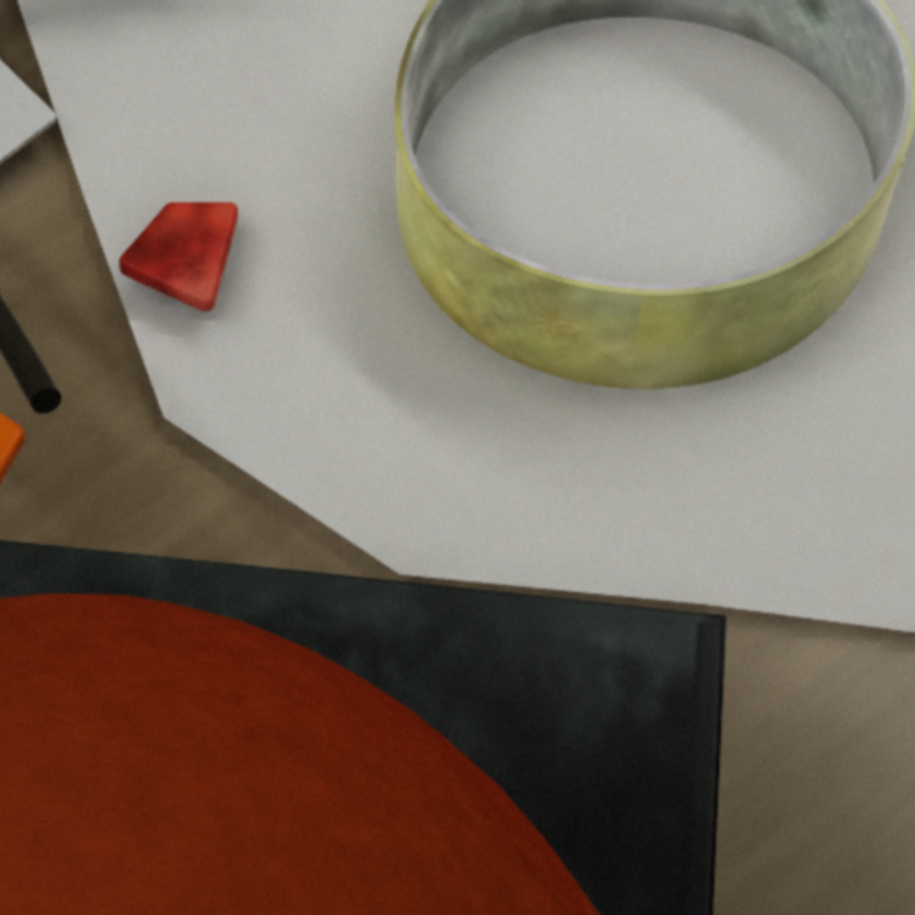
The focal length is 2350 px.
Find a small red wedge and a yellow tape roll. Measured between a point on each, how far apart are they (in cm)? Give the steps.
Small red wedge: pixel (182, 248), depth ≈ 39.1 cm
Yellow tape roll: pixel (662, 316), depth ≈ 36.3 cm
Offset across the image ≈ 7.5 cm
Depth offset = 39.1 − 36.3 = 2.8 cm
Straight-line distance = √(offset across the image² + depth offset²) = √(7.5² + 2.8²) = 8.0 cm
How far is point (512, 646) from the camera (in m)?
0.247
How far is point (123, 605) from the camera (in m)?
0.156
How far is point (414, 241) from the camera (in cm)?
38.6
